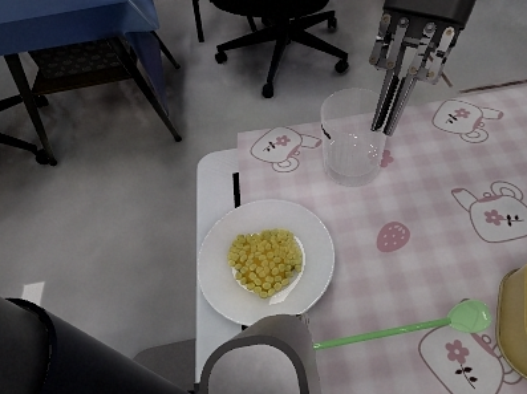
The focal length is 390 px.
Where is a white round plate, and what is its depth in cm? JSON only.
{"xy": [305, 238], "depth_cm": 45.3}
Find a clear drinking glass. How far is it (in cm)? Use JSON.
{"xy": [359, 149], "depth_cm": 44.0}
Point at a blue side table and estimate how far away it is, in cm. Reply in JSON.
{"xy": [122, 7], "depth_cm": 126.3}
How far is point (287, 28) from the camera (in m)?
1.858
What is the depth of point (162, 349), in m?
1.135
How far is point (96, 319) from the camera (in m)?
1.238
